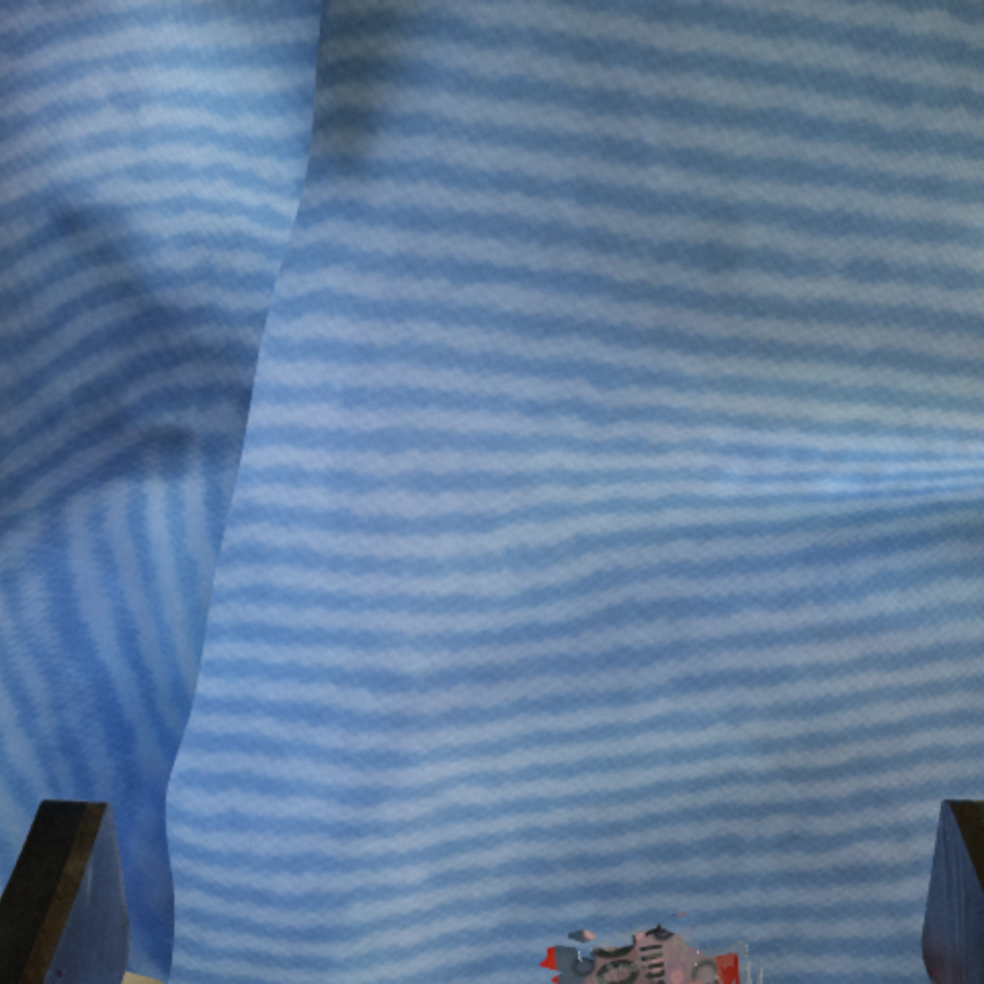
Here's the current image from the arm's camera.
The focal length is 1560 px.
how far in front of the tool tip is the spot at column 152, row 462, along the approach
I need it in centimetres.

8.6

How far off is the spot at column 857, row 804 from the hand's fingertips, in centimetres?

10.7

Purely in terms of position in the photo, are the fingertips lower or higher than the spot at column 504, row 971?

higher

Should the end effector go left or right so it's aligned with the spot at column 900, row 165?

right

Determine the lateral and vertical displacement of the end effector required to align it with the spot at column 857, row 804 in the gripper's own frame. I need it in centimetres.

5.8 to the right, 5.5 down

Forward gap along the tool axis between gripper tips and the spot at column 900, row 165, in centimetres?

7.1

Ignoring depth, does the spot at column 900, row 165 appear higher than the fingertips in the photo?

yes

